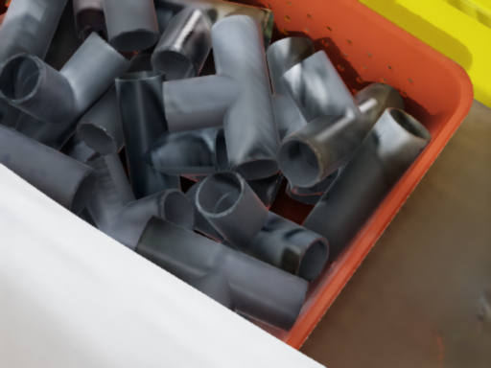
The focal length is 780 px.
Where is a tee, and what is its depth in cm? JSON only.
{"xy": [311, 93], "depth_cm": 35.8}
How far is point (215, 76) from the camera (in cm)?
36.5
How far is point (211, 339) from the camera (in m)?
0.18
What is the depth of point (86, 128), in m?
0.40
